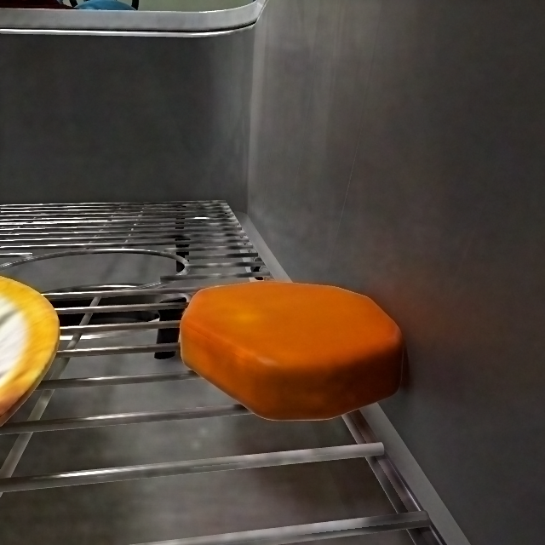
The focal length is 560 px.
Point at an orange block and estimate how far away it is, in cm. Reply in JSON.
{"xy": [289, 366], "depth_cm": 14.3}
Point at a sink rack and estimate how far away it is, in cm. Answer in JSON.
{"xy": [389, 473], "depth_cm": 13.3}
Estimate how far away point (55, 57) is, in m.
0.63
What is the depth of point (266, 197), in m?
0.46
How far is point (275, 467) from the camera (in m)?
0.18
